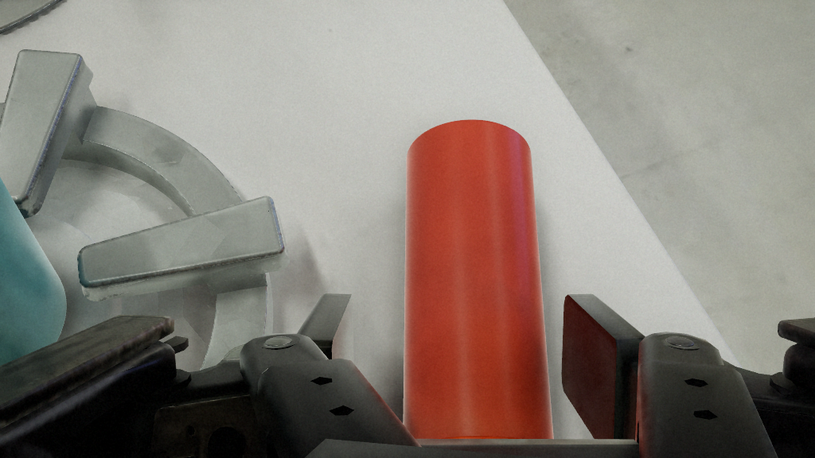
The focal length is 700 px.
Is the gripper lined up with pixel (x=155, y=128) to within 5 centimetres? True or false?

False

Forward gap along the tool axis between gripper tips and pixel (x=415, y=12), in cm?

10.4

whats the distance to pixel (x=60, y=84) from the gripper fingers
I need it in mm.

123

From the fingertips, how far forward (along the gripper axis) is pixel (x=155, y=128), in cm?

4.9

